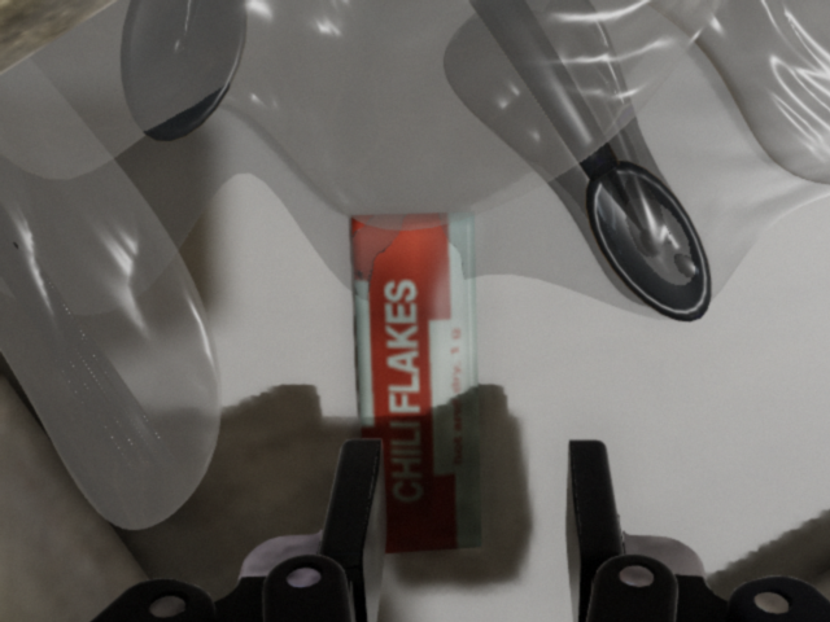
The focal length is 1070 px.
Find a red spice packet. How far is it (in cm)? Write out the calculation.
Pixel: (416, 287)
Endpoints: (359, 391), (478, 387)
Span in the image = √((478 − 359)² + (391 − 387)²) = 119 px
Actual span ≈ 2.5 cm
Distance from the camera = focal length × actual span / span in the image = 1070 × 2.5 / 119 = 22.5 cm
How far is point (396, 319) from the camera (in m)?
0.222
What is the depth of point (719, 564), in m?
0.239
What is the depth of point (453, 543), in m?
0.234
